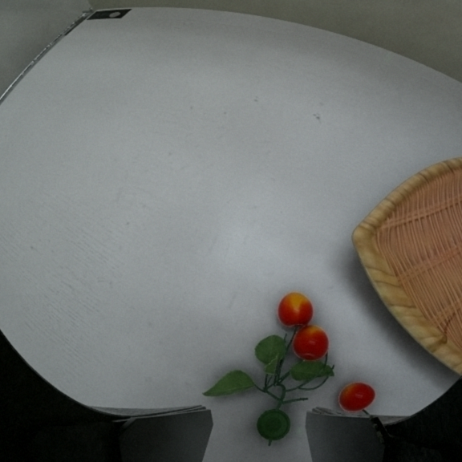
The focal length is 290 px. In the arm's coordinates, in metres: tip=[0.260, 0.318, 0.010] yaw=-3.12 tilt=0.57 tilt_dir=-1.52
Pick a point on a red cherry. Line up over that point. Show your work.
Red cherry: at (353, 399)
Where the gripper would land: (265, 372)
Error right in the picture ≈ 0.056 m
Error up in the picture ≈ -0.017 m
Picture right, in the arm's axes = (cos(yaw), sin(yaw)) = (cos(-3.12), sin(-3.12)) = (-1.000, -0.022)
Picture up, in the arm's axes = (-sin(yaw), cos(yaw)) = (0.022, -1.000)
Move = error right * picture right + error up * picture up = 0.056 * (-1.000, -0.022) + (-0.017) * (0.022, -1.000) = (-0.056, 0.016) m
Goal = tip + move = (0.260, 0.318) + (-0.056, 0.016) = (0.204, 0.334) m
Length of the move = sqrt((-0.056)^2 + 0.016^2) = 0.058 m
Lined up before moving (within 0.02 m)? 0.058 >= 0.02, so no
